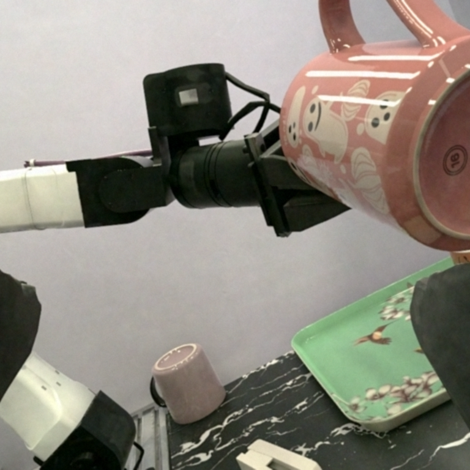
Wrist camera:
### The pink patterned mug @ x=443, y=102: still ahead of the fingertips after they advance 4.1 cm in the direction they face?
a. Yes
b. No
a.

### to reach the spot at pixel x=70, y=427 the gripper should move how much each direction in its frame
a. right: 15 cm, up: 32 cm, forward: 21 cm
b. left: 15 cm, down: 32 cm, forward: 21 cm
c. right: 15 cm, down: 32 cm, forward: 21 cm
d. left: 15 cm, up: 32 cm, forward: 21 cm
b.

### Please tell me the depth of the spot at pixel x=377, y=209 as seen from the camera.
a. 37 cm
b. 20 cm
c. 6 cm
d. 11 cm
b.

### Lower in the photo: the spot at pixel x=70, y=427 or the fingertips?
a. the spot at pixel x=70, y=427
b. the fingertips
a.

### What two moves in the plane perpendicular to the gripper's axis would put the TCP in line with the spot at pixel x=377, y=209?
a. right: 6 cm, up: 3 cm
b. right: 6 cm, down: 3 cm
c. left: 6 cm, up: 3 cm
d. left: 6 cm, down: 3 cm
b.

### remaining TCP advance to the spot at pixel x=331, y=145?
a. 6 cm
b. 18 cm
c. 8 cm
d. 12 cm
d.

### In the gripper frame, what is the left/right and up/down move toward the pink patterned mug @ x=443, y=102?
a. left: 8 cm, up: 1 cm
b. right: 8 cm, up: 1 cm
b.

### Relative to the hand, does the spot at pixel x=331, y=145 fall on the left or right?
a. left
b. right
b.

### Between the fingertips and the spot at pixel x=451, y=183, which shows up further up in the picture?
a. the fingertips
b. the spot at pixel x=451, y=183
b.

